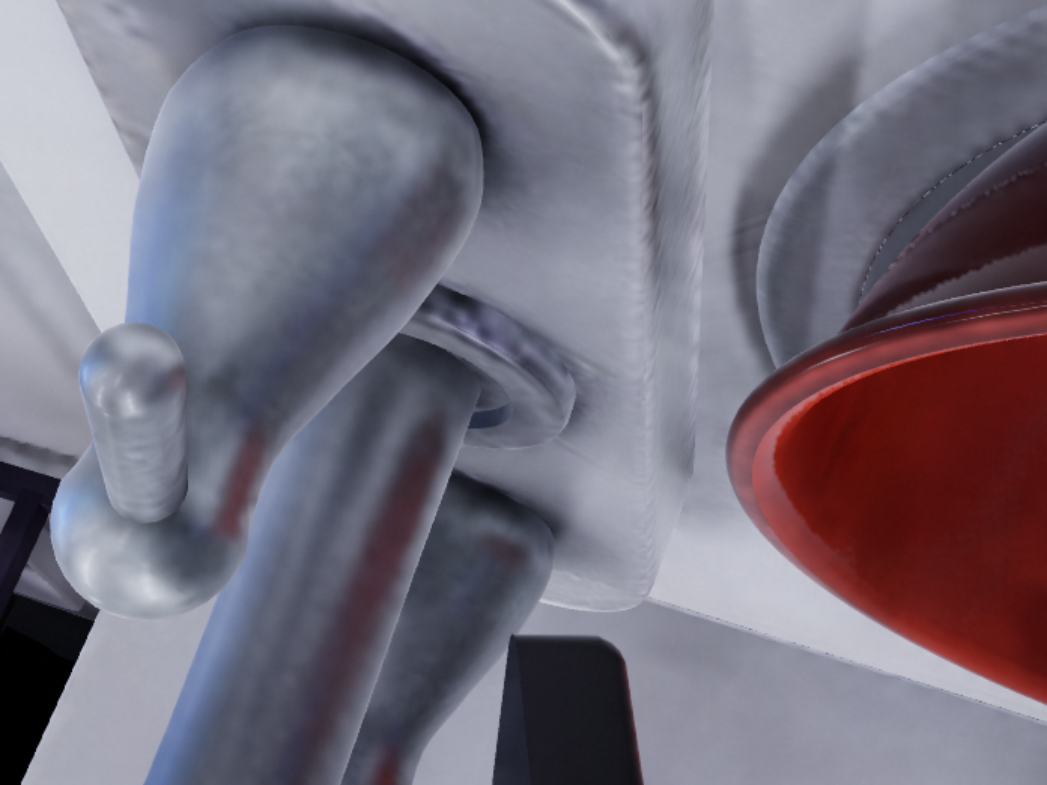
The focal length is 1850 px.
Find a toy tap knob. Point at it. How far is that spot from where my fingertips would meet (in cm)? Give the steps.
Where the fingertips would meet: pixel (221, 713), depth ≈ 12.1 cm
Toy tap knob: pixel (188, 423), depth ≈ 14.9 cm
Ahead = object depth − fingertip depth = 14.9 − 12.1 = 2.8 cm
Right of the fingertips ≈ -0.4 cm
Down from the fingertips ≈ -1.8 cm
Distance = √(ahead² + right² + down²) = √(2.8² + (-0.4)² + (-1.8)²) = 3.4 cm
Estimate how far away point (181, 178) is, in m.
0.155
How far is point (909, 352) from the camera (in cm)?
15.0
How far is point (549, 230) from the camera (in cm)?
17.5
